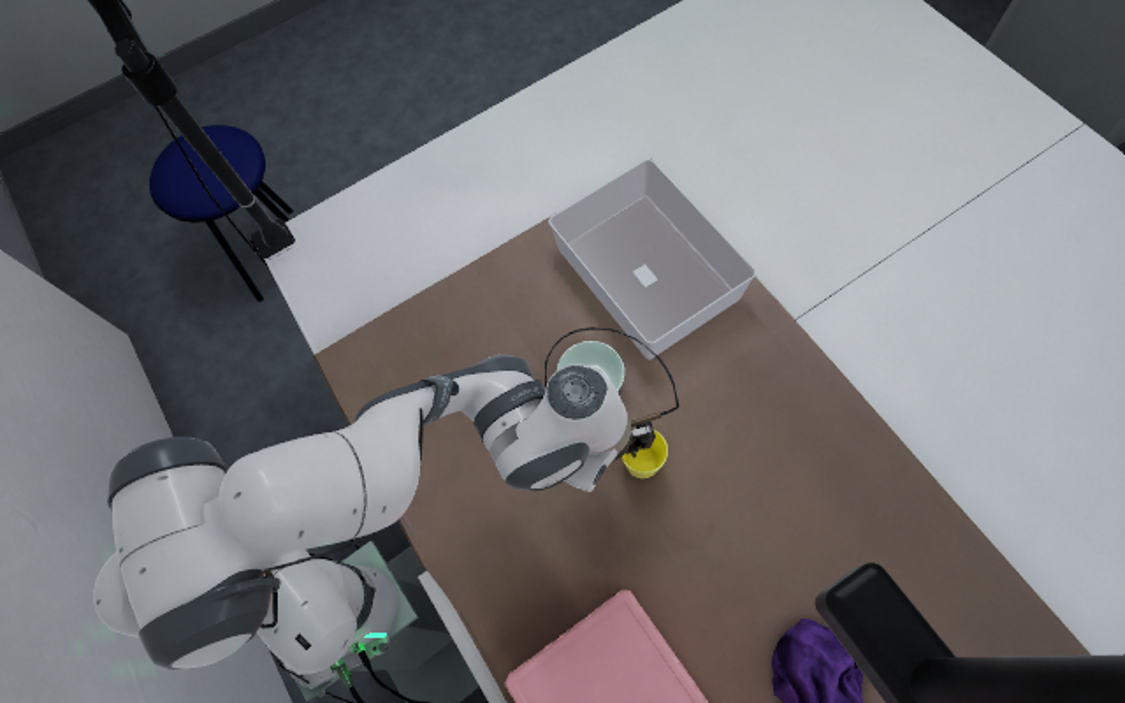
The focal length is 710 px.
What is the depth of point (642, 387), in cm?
129.0
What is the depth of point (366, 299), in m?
1.404
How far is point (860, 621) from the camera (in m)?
0.287
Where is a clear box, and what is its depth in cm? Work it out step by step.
Position in the image: (638, 268)
Edges: (599, 188), (706, 321)
Span in pixels = sqrt((706 - 599)**2 + (321 - 188)**2) = 171 px
Actual span ~ 33.0 cm
Distance from the camera = focal length * actual span / span in pixels = 710 * 33.0 / 171 = 137.0 cm
